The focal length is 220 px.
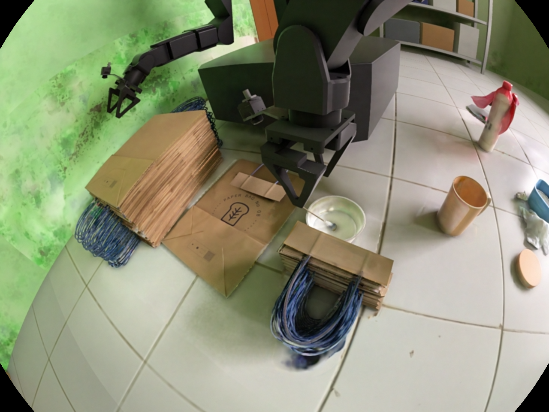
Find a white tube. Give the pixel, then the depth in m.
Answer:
[488,136], 0.437 m

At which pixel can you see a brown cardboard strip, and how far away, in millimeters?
(304, 242), 310 millimeters

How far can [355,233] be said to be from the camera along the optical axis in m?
0.39

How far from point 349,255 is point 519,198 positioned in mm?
588

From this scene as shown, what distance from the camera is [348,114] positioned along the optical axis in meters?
0.23

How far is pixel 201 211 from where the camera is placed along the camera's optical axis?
0.51 m

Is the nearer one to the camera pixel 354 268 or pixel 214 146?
pixel 354 268

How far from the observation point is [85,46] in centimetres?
40.8

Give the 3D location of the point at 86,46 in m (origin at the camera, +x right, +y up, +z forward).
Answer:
(-0.665, 0.566, 0.411)

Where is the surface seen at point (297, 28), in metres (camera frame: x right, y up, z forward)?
(0.018, 0.143, 0.134)

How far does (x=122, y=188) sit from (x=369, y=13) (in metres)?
0.48

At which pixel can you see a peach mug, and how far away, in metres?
[449,219], 0.329 metres

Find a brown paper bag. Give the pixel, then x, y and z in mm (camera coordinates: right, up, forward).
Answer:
(241, 229), at (-70, -49, 455)

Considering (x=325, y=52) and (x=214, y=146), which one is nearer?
(x=325, y=52)

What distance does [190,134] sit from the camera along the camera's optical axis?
0.49m

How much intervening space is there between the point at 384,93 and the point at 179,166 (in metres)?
0.61

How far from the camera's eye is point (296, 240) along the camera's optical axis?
1.027 ft

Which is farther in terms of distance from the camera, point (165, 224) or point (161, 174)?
point (165, 224)

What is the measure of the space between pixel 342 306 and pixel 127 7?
3.785ft

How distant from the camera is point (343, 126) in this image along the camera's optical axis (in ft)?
0.69

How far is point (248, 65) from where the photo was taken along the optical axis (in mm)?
488
